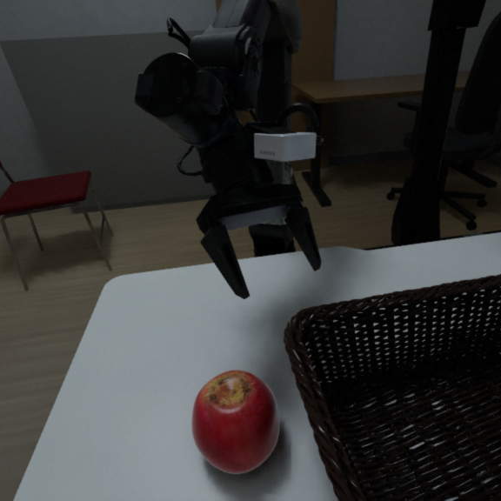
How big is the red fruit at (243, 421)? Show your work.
Actual span ≈ 7.6 cm
Opposite edges: (191, 421), (278, 421)
Apparent span = 278 − 191 = 87 px
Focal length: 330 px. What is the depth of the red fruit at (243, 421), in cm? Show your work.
Distance = focal length × actual span / apparent span = 330 × 7.6 / 87 = 28.8 cm
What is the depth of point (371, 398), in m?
0.33
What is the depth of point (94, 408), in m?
0.36
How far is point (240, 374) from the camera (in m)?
0.30
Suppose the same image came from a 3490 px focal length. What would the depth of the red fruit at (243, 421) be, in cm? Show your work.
Distance = focal length × actual span / apparent span = 3490 × 7.6 / 87 = 304.9 cm
